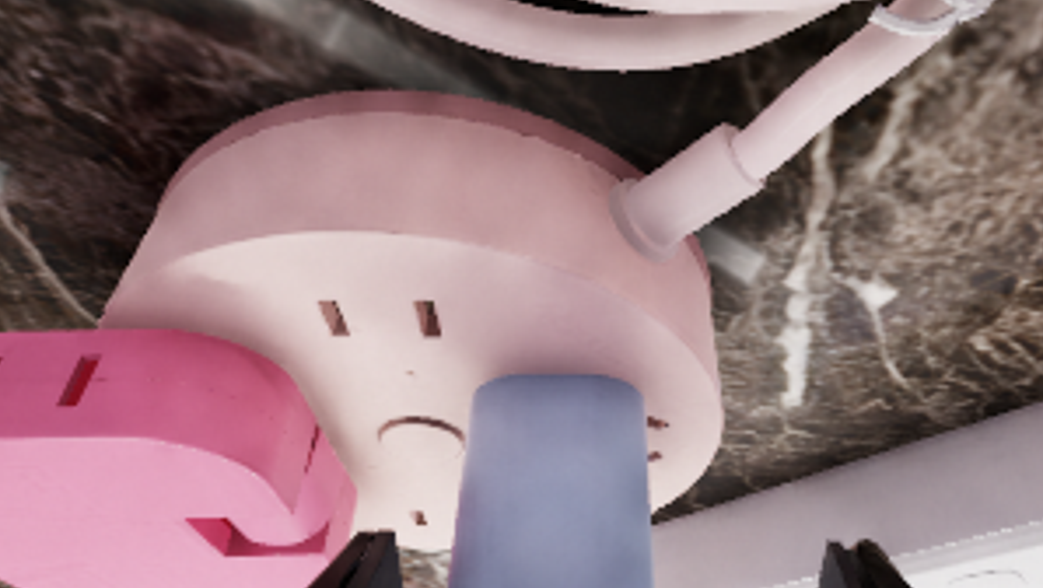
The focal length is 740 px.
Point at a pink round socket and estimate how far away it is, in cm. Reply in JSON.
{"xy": [551, 274], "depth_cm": 9.3}
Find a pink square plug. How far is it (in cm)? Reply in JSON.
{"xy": [47, 495], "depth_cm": 10.1}
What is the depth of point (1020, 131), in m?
0.11
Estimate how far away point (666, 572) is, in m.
0.21
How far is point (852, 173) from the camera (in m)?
0.12
